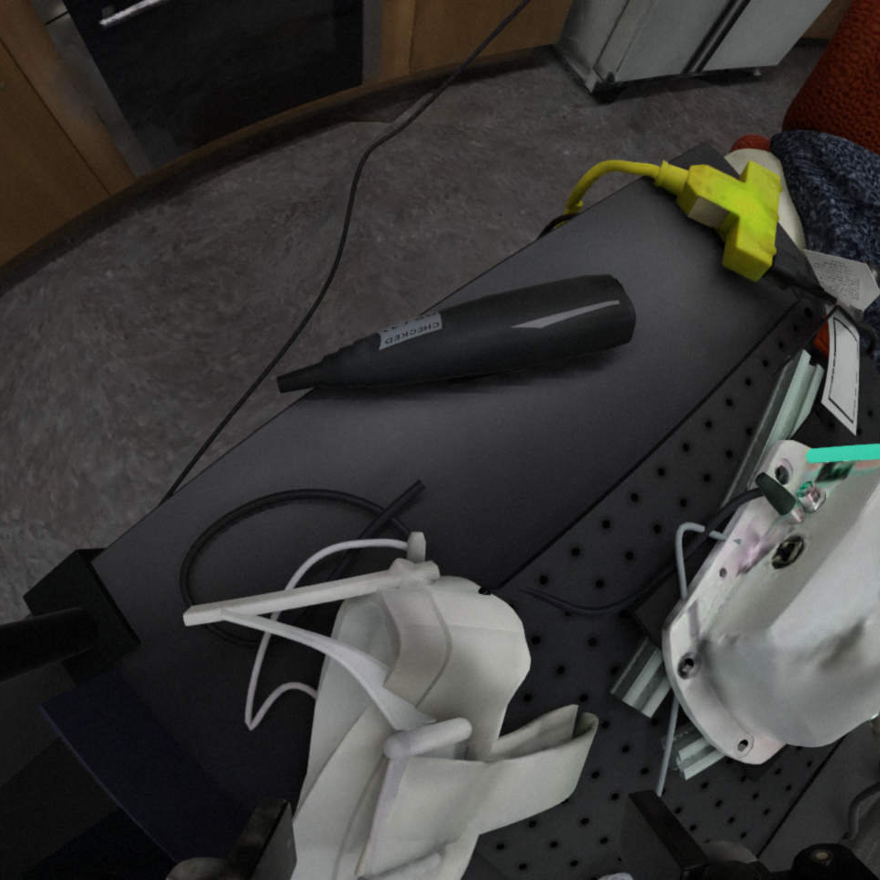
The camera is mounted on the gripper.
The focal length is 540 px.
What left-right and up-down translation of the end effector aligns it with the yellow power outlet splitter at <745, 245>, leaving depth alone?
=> 217 mm to the right / 263 mm up
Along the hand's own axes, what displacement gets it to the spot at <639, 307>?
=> 137 mm to the right / 220 mm up / 198 mm forward
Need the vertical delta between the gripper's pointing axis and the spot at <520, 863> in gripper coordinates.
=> 153 mm down
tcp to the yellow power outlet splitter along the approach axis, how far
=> 167 mm
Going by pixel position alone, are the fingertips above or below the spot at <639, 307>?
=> below
